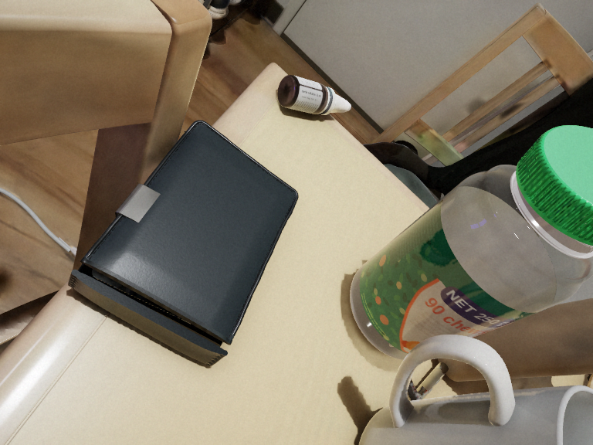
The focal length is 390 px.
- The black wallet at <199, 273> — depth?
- 7.8 inches
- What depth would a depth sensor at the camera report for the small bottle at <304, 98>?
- 12.5 inches
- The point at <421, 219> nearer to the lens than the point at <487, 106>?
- Yes
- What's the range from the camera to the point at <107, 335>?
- 7.3 inches
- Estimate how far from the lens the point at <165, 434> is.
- 7.2 inches
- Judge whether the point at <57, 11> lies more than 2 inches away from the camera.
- Yes
